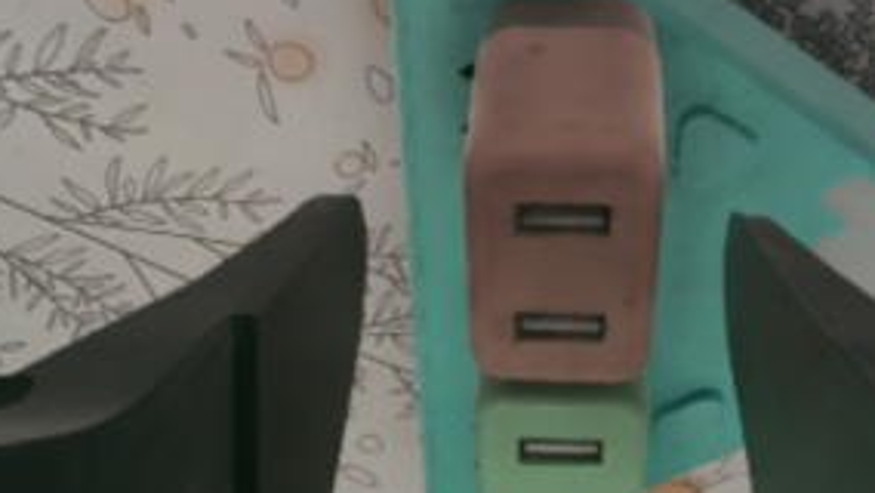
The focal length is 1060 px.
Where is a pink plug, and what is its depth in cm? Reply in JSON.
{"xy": [559, 321], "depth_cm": 14.6}
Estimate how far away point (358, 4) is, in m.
0.20
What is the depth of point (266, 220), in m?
0.22
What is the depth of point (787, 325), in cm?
11.3
